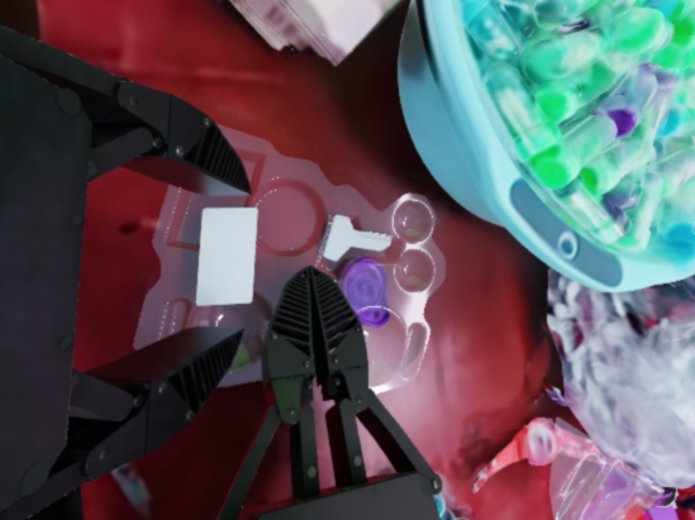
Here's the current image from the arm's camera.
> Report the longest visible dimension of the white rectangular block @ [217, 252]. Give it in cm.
5.4
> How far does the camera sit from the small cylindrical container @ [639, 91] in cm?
18.4
